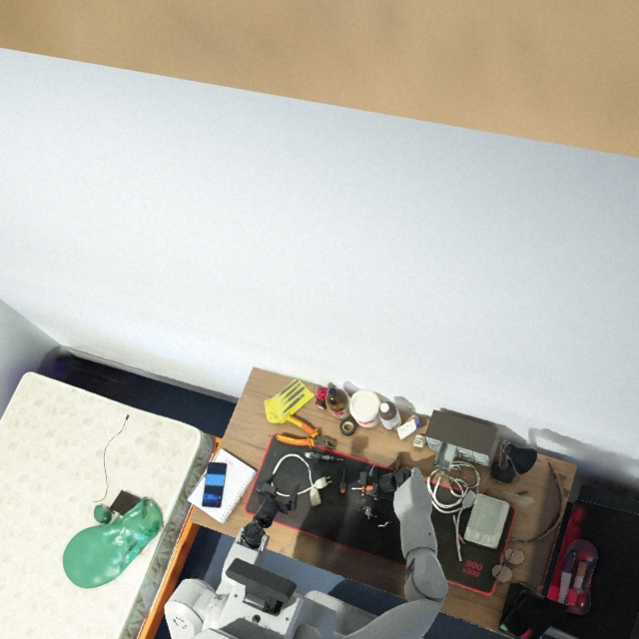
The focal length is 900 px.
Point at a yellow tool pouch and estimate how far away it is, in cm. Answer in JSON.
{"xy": [284, 407], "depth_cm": 332.0}
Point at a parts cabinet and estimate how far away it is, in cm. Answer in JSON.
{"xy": [462, 437], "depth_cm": 298.4}
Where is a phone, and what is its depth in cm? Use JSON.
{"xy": [215, 494], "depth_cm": 323.0}
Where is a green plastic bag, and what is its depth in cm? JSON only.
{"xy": [115, 546], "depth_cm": 348.9}
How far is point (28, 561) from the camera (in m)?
3.58
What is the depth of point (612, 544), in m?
2.92
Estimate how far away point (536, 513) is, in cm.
299.3
